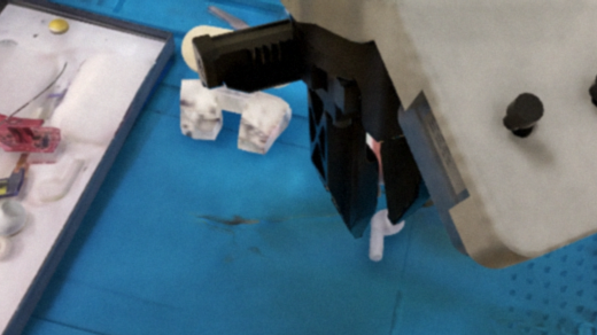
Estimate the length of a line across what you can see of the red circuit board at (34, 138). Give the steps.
True size ≈ 2.5 cm
Opposite edges: (7, 115), (50, 152)
Size in the image = sqrt((50 - 7)^2 + (152 - 115)^2) = 57 px
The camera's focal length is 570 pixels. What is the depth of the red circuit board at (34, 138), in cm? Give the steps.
Distance from the camera = focal length * true size / size in the image = 570 * 2.5 / 57 = 25.0 cm
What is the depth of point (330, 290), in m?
0.253
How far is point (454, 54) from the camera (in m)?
0.109
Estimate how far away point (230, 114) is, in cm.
29.8
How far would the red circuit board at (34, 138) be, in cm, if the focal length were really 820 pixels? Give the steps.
Distance from the camera = focal length * true size / size in the image = 820 * 2.5 / 57 = 36.0 cm
